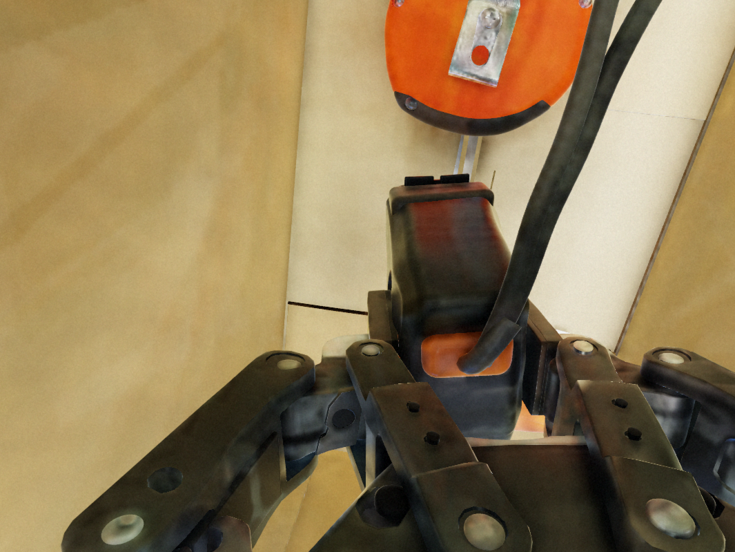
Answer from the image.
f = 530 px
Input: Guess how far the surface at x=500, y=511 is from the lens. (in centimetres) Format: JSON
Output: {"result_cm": 7.0}
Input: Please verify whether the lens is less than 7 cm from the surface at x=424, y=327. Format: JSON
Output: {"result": false}
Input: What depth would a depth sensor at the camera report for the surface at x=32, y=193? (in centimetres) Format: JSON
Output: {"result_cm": 10.5}
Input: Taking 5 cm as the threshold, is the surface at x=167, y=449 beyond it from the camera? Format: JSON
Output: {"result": true}
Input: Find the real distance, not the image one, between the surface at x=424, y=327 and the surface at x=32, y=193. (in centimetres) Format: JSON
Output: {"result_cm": 8.4}
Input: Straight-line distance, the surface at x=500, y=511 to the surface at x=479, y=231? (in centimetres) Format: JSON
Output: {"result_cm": 8.6}
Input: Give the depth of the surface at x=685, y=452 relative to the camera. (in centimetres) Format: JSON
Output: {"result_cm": 11.1}
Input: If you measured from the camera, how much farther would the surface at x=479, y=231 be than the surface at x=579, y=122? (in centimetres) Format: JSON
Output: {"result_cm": 4.4}
